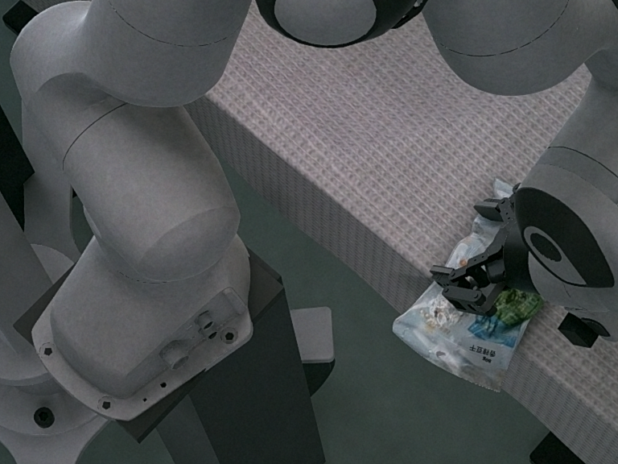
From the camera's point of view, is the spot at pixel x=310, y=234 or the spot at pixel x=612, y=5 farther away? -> the spot at pixel x=310, y=234
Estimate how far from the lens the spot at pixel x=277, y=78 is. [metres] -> 1.92 m
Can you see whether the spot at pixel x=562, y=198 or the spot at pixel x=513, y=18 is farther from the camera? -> the spot at pixel x=562, y=198
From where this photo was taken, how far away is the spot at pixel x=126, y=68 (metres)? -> 1.38 m
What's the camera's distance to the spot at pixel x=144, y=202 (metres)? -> 1.46 m
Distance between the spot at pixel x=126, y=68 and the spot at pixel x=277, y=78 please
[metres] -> 0.55 m
